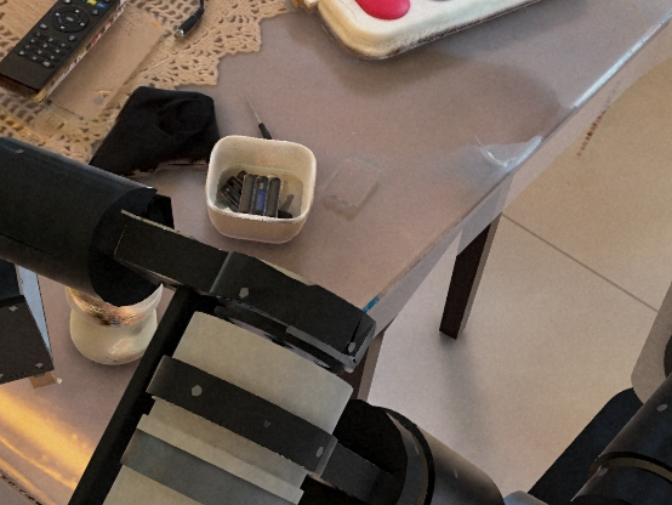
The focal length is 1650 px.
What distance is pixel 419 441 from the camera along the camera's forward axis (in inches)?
34.68

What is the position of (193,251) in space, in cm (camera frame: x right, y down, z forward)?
(-6.7, 0.0, 78.5)

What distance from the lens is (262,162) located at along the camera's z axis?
1.388 m

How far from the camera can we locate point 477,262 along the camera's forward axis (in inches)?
85.22

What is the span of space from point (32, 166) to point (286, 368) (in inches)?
8.17

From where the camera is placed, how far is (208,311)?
80.1 cm

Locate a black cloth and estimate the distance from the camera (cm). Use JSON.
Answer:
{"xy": [186, 120], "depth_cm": 140.7}

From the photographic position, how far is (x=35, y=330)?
1079mm

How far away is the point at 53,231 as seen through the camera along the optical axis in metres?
0.828

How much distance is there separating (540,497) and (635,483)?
0.712 m

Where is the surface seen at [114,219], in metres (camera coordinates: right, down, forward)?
(-0.108, -0.016, 0.817)

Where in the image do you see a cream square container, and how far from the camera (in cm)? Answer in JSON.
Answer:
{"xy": [269, 154], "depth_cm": 138.4}

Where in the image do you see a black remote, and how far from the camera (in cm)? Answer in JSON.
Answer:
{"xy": [38, 55], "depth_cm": 141.3}

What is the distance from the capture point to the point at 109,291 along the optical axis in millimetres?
832

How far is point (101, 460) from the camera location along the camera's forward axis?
774 mm
